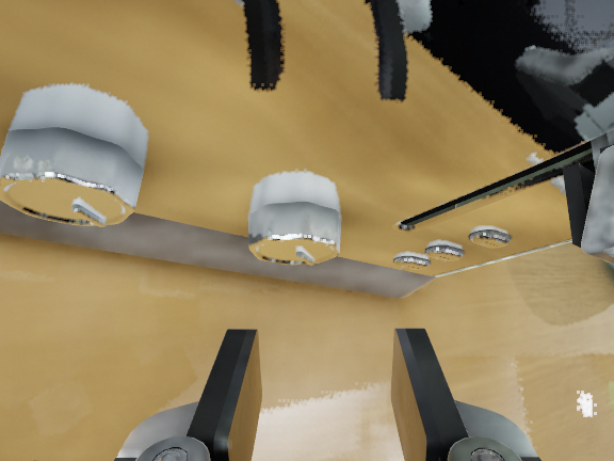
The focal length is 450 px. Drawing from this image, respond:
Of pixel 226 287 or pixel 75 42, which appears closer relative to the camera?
pixel 75 42

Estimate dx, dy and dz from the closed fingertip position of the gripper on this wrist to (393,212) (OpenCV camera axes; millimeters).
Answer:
(20, -39, 12)

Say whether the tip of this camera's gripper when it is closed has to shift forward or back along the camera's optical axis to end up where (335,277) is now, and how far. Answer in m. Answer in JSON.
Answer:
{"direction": "forward", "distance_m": 0.070}

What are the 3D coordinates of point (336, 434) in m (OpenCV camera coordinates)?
(0.012, 0.085, 0.186)

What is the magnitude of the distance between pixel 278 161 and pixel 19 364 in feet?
0.317

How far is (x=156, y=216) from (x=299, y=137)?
0.193 feet

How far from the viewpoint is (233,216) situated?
0.130 m

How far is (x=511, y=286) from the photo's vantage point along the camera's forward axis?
29.1cm

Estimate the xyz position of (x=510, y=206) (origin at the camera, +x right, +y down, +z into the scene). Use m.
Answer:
(0.057, -0.007, 0.124)

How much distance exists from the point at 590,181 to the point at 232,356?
3.31 inches

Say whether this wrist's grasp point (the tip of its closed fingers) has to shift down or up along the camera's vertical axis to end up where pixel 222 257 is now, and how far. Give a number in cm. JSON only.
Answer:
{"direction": "up", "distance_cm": 2.4}

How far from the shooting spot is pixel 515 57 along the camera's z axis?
7.1cm

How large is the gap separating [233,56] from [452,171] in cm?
5.9

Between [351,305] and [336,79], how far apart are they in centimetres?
14.6

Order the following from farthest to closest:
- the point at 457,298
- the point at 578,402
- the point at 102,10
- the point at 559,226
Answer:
the point at 578,402 > the point at 457,298 > the point at 559,226 > the point at 102,10

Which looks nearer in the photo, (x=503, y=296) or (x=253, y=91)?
(x=253, y=91)

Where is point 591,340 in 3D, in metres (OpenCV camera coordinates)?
(0.223, 0.086, 0.342)

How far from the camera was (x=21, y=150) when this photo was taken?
87mm

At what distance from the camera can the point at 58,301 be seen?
0.455ft

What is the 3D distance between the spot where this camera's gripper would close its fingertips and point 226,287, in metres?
0.067

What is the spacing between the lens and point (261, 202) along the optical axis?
0.395 feet

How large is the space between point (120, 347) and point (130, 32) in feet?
0.360

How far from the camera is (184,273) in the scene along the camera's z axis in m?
0.164

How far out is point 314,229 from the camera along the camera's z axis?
0.119m

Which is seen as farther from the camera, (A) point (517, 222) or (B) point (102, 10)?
(A) point (517, 222)

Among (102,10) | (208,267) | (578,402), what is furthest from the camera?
(578,402)

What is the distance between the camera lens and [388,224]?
0.448 ft
